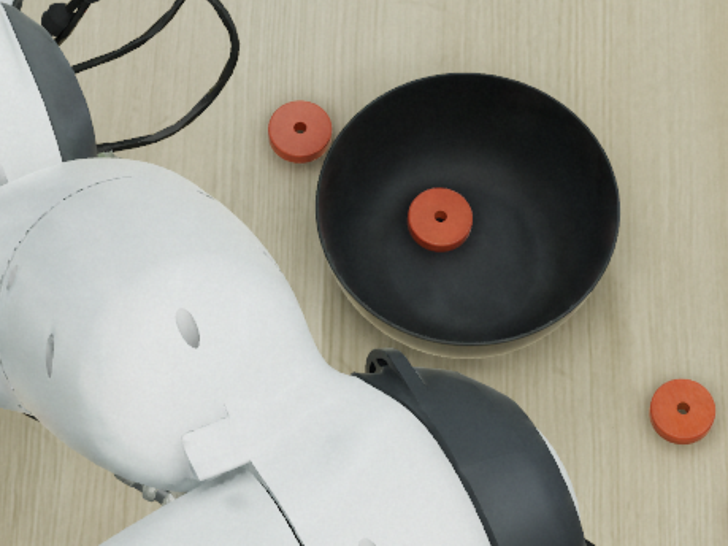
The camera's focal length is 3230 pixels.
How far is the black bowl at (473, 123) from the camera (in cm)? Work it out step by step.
Real size ≈ 17.1 cm
Edges: (316, 215), (620, 215)
Apparent size = 620 − 316 = 304 px
Depth = focal length × real size / apparent size = 3230 × 17.1 / 304 = 181.7 cm
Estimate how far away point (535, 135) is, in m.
1.87
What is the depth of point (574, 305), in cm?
177.6
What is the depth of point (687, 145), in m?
1.91
